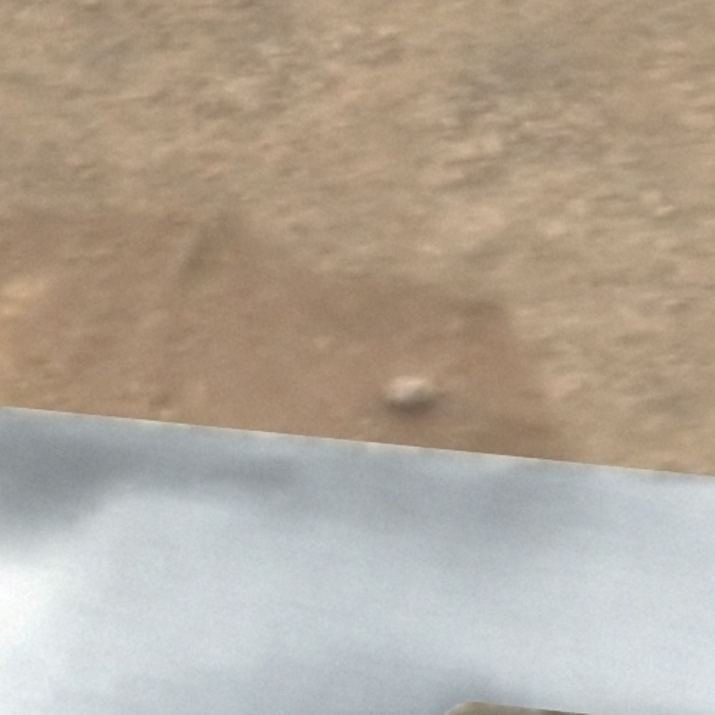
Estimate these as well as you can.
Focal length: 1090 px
Estimate the camera's range to pixel <396, 653>.
=> The distance between the lens and pixel <396, 653> is 5.4 inches.
Depth estimate for pixel <688, 678>, please.
=> The distance between the lens and pixel <688, 678> is 5.2 inches.
Between pixel <295, 467> and pixel <396, 653>, what's the distance?
=> In the real scene, pixel <295, 467> and pixel <396, 653> are separated by 1.3 inches, point to point.
